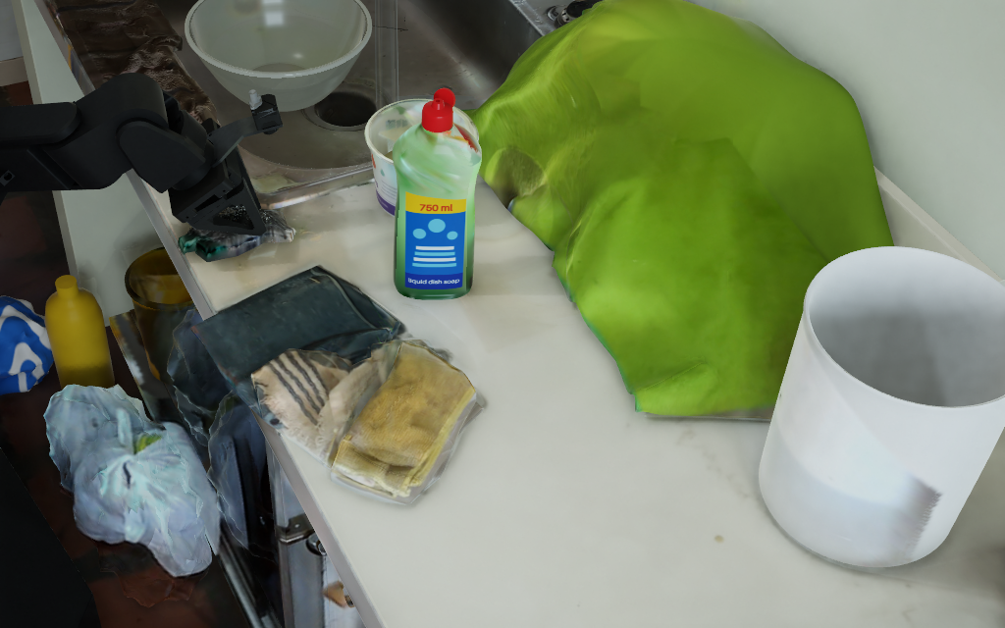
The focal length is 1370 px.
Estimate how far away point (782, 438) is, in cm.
111.6
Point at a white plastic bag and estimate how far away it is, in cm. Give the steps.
Position in the image: (136, 480)
Endpoints: (73, 515), (190, 465)
Span in the image = √((190 - 73)² + (515 - 465)²) = 127 px
Real span ≈ 20.5 cm
Distance = focal length × real span / span in the image = 1370 × 20.5 / 127 = 221.1 cm
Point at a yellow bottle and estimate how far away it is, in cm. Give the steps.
Position in the image: (76, 322)
Endpoints: (49, 338), (104, 328)
Span in the image = √((104 - 49)² + (338 - 328)²) = 56 px
Real span ≈ 9.6 cm
Distance = focal length × real span / span in the image = 1370 × 9.6 / 56 = 234.9 cm
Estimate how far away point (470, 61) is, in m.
1.865
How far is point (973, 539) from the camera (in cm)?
116.5
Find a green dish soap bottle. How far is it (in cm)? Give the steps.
Position in the image: (425, 222)
Endpoints: (394, 211), (474, 211)
Span in the image = 474 - 394 = 80 px
Real span ≈ 7.5 cm
Distance = focal length × real span / span in the image = 1370 × 7.5 / 80 = 128.4 cm
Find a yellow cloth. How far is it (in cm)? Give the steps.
Position in the image: (408, 459)
Endpoints: (365, 405), (447, 455)
Span in the image = √((447 - 365)² + (455 - 405)²) = 96 px
Real span ≈ 8.3 cm
Distance = focal length × real span / span in the image = 1370 × 8.3 / 96 = 118.4 cm
